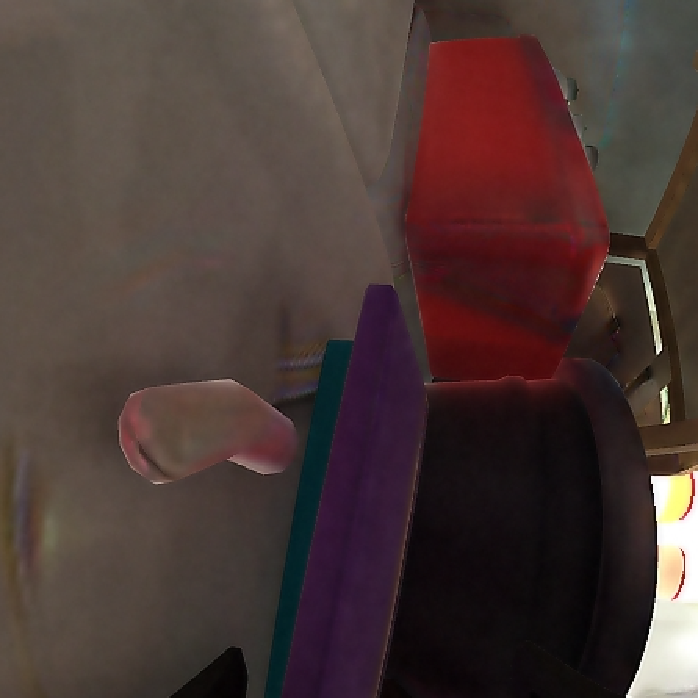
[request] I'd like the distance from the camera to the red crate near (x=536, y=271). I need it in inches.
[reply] Estimated at 11.7 in.
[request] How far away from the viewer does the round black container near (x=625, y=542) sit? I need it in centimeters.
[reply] About 19.4 cm.
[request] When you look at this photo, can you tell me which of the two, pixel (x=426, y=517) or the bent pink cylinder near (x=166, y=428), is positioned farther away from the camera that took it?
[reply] Pixel (x=426, y=517) is further.
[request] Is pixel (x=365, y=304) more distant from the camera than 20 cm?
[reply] Nope
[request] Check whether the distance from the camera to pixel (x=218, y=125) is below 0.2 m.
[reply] Yep
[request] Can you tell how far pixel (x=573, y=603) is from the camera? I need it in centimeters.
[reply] Its depth is about 20.4 cm.
